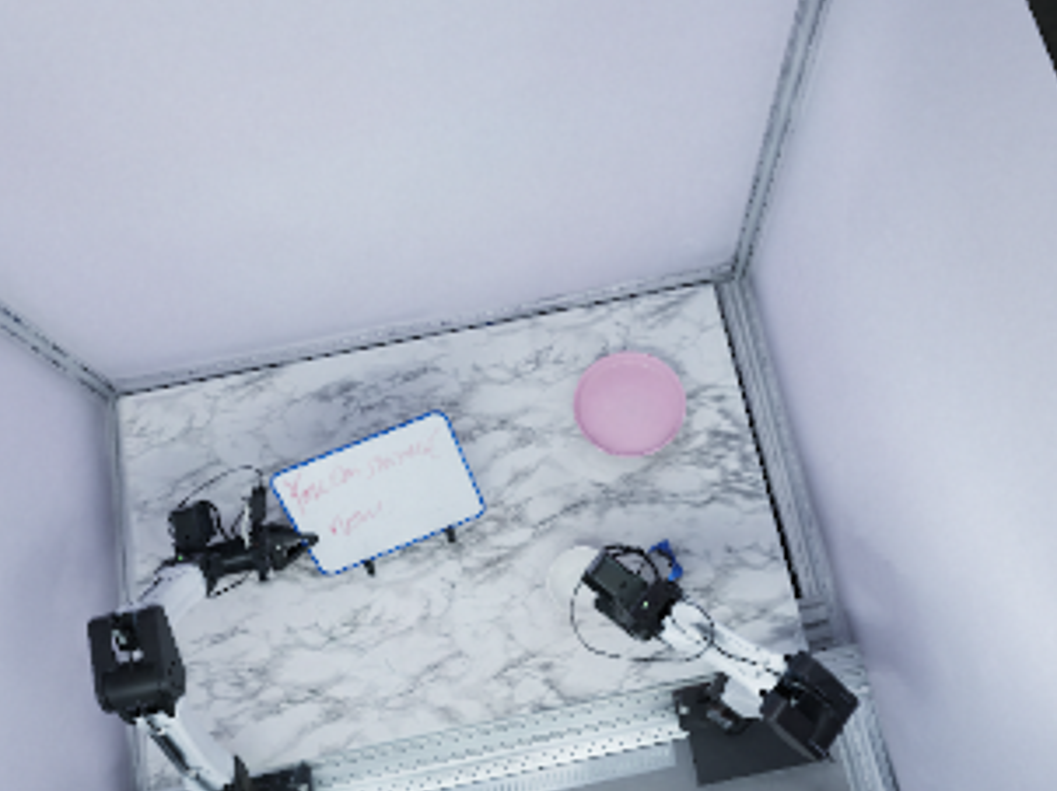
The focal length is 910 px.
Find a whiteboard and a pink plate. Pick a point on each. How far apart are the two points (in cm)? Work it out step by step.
Whiteboard: at (432, 481), depth ~ 151.7 cm
Pink plate: at (635, 400), depth ~ 164.1 cm
Offset across the image ~ 37.3 cm
Depth offset = 164.1 - 151.7 = 12.4 cm
Total distance = sqrt(offset across the image**2 + depth offset**2) = sqrt(37.3**2 + 12.4**2) = 39.3 cm
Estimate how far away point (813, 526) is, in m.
1.62
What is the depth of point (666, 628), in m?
1.19
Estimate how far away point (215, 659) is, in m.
1.54
